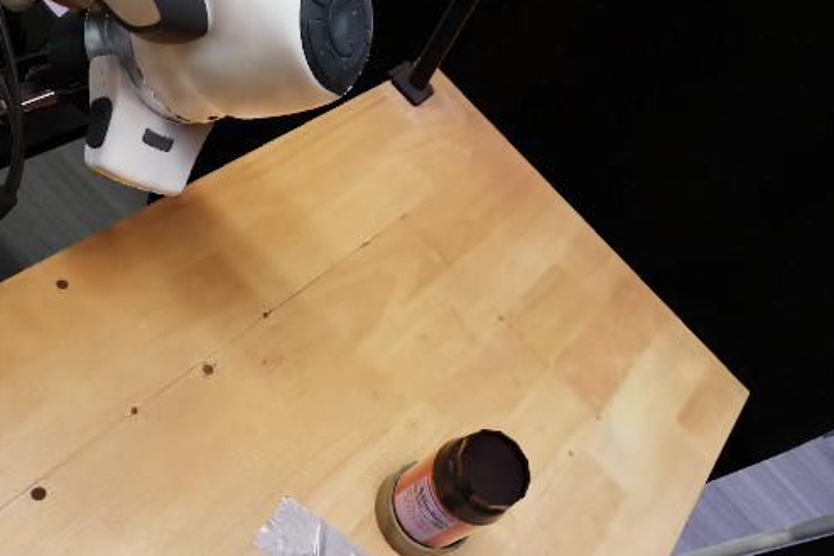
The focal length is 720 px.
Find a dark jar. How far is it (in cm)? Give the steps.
Pixel: (429, 512)
Opposite edges: (435, 450), (486, 526)
Apparent size = sqrt((486 - 435)^2 + (526 - 450)^2) = 92 px
Actual size: about 6.8 cm
Distance = focal length * actual size / apparent size = 720 * 6.8 / 92 = 53.2 cm
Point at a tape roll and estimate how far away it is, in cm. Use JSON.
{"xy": [384, 502], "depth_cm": 60.3}
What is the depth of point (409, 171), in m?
0.81
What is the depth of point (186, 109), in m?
0.44
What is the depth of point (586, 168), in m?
0.92
